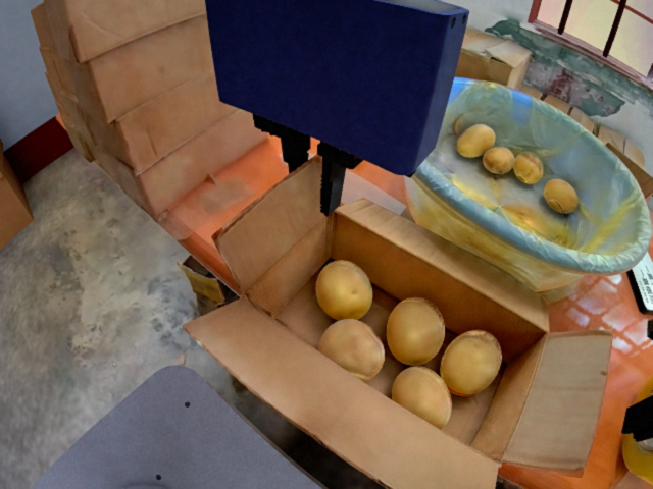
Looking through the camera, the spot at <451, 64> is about 12.9 centimeters away.
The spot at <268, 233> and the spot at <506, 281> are 20.3 centimeters apart.
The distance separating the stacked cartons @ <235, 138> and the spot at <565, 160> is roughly 47.4 centimeters.
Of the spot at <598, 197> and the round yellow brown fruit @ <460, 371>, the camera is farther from the spot at <598, 197>.
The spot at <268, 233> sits 22.7 centimeters from the camera.
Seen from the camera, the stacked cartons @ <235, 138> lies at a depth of 41.0 centimeters.
